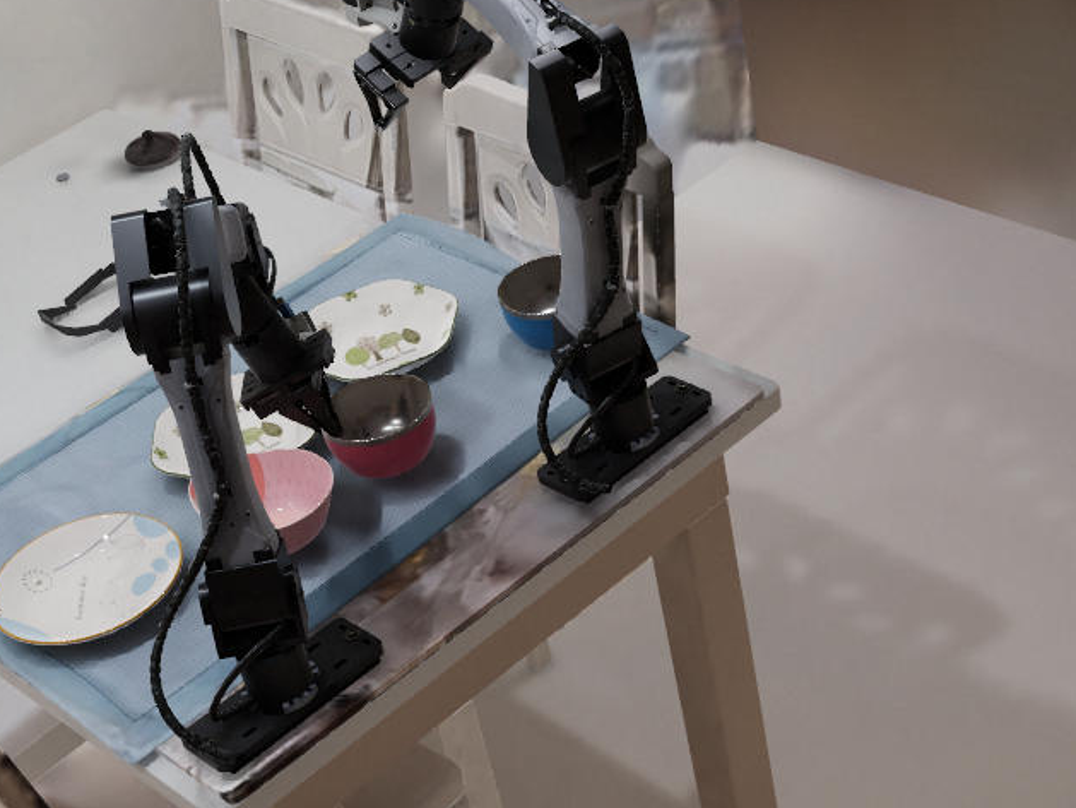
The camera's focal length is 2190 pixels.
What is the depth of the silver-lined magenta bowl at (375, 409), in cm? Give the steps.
Actual size ~ 11.5 cm
Edges: (326, 444), (434, 408)
Size in pixels = sqrt((434 - 326)**2 + (444 - 408)**2) = 114 px
Distance = focal length * actual size / size in pixels = 2190 * 11.5 / 114 = 220.9 cm
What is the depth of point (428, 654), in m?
2.06
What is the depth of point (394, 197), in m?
2.84
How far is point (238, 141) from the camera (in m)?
3.07
